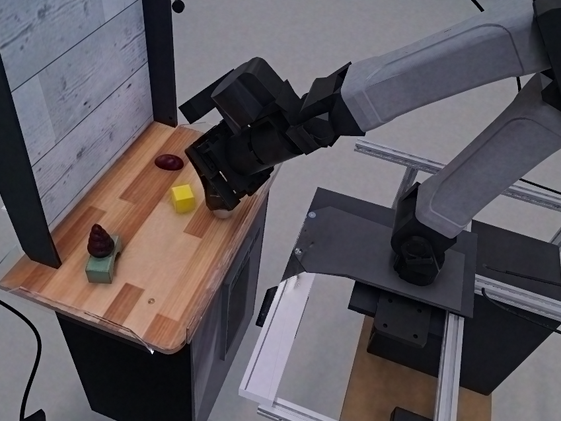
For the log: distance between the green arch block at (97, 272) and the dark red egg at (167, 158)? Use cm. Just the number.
24.1
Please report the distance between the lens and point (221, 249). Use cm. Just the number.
70.2
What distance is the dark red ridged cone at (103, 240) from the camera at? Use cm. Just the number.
62.1
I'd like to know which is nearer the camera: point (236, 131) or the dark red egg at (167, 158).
point (236, 131)
